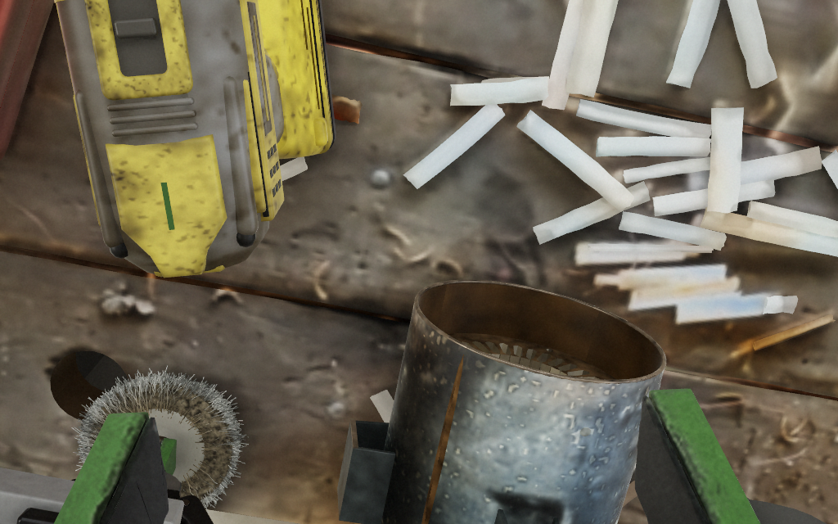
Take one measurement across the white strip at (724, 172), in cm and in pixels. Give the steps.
Physical size ~ 6.0 cm
Opposite edges: (723, 212), (727, 108)
Size in pixels = sqrt((727 - 723)**2 + (212 - 108)**2) = 104 px
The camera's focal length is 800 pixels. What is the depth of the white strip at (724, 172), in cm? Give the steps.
Depth = focal length * physical size / size in pixels = 800 * 6.0 / 104 = 46.2 cm
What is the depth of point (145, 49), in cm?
21.9
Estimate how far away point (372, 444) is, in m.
0.445
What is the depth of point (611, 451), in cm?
37.8
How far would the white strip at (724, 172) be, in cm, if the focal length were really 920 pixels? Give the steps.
Depth = focal length * physical size / size in pixels = 920 * 6.0 / 104 = 53.1 cm
